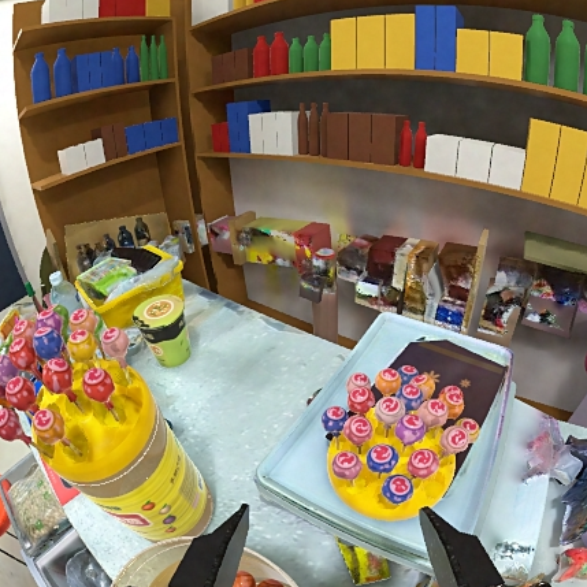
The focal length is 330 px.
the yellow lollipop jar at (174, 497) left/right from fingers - 0.165 meters left
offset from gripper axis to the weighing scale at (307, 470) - 0.027 meters left, then 0.097 meters down
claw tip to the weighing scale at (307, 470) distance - 0.219 meters
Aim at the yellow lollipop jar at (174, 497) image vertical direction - down
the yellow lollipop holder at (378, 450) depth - 0.232 meters
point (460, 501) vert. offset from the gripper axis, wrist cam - 0.123 meters down
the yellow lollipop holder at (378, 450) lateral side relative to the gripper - right
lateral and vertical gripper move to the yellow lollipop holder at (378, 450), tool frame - 0.036 meters right, then 0.028 meters down
